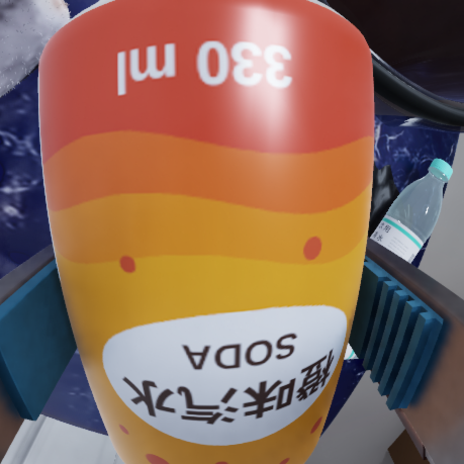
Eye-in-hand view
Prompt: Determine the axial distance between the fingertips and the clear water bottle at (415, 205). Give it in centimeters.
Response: 22.0

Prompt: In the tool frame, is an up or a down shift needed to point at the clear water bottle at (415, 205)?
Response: down

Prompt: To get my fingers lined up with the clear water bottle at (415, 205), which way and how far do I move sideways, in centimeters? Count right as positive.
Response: 24.3

